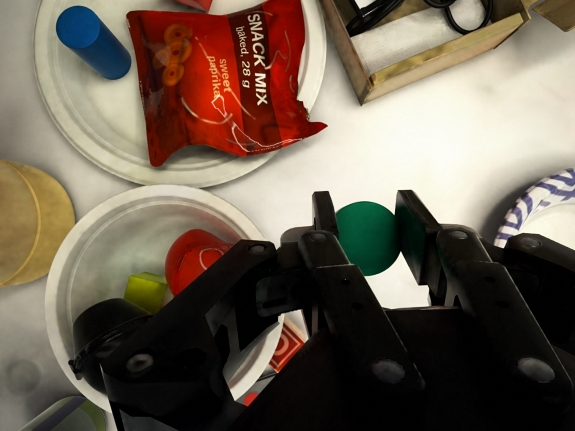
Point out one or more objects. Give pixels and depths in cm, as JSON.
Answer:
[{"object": "blue block", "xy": [110, 50], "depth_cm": 29.5}, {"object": "cardboard box", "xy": [443, 59], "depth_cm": 30.0}, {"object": "red chips bag", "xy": [243, 57], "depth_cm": 29.0}]

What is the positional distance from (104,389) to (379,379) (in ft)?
0.755

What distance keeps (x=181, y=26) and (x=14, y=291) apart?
0.243m

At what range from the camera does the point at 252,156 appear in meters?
0.310

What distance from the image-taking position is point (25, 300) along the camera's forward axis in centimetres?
32.7

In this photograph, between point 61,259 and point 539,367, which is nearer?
point 539,367

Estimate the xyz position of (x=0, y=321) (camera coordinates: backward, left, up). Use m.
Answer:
(-0.326, 0.226, -0.084)

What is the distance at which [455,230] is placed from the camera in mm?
125

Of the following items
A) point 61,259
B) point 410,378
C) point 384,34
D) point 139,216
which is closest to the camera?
point 410,378

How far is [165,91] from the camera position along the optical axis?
291 millimetres

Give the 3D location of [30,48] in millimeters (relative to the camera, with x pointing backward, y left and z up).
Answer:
(-334, 208, 135)

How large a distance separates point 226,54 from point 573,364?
10.72 inches

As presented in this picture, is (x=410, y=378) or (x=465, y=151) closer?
(x=410, y=378)

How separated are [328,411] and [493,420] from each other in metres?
0.028

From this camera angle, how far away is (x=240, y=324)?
12.3 centimetres

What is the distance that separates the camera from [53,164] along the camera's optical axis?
0.331 metres

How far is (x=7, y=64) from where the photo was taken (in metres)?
0.334

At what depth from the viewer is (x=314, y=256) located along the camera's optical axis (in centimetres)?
11.4
